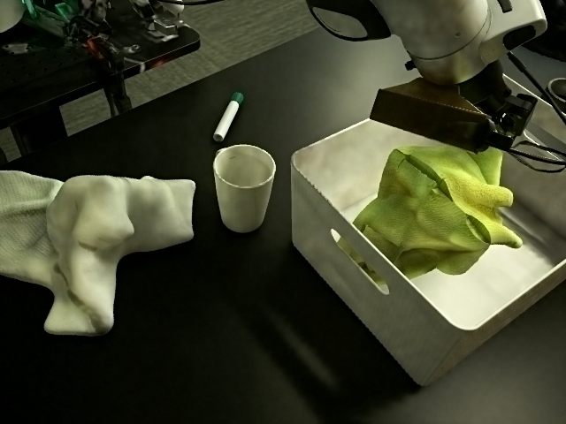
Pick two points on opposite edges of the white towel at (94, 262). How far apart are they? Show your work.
True span ≈ 19.3 cm
Opposite edges: (91, 336), (98, 175)
Span in the image = √((98 - 91)² + (336 - 175)²) = 161 px
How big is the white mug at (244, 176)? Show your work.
True span ≈ 12.4 cm
Opposite edges: (244, 144), (244, 232)
Span in the image = 232 - 144 = 88 px
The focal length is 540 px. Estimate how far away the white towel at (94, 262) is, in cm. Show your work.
Distance = focal length · true span / span in the image = 540 · 19.3 / 161 = 64.7 cm
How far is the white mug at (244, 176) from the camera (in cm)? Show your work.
Distance = focal length · true span / span in the image = 540 · 12.4 / 88 = 76.1 cm
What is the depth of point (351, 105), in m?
0.990
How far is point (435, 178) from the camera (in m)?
0.628
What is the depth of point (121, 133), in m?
0.889
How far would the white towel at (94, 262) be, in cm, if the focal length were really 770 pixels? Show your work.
Distance = focal length · true span / span in the image = 770 · 19.3 / 161 = 92.3 cm
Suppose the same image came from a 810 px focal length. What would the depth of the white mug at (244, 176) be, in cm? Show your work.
Distance = focal length · true span / span in the image = 810 · 12.4 / 88 = 114.1 cm
